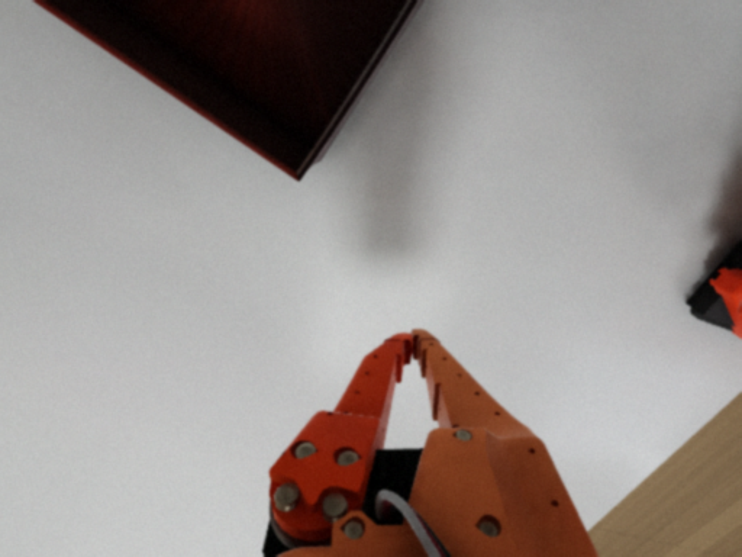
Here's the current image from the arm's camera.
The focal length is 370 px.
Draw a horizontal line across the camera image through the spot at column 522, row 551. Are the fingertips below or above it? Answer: Above
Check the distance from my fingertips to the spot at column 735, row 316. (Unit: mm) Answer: 207 millimeters
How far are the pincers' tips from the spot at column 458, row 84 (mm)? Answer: 118 millimeters
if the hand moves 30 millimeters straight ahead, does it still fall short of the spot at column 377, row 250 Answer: Yes
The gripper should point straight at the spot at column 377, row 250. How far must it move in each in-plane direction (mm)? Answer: 0 millimeters to the left, 14 millimeters up
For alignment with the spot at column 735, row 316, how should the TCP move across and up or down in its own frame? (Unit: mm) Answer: 201 millimeters to the right, 21 millimeters down
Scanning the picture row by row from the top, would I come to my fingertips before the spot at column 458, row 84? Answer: No
